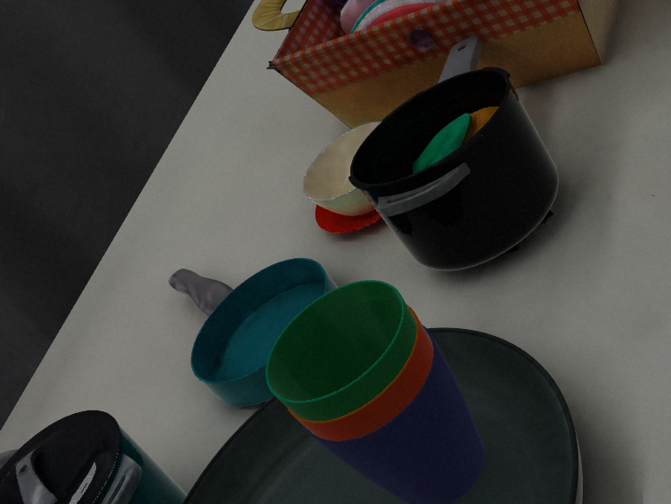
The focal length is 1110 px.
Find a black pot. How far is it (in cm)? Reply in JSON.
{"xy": [443, 232], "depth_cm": 66.8}
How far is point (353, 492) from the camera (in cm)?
61.3
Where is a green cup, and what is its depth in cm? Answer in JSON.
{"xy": [314, 352], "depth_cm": 57.0}
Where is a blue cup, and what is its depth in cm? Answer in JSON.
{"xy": [427, 443], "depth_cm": 52.9}
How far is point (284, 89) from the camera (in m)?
1.08
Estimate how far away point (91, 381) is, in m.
0.88
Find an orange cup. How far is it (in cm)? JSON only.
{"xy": [397, 399], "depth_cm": 51.0}
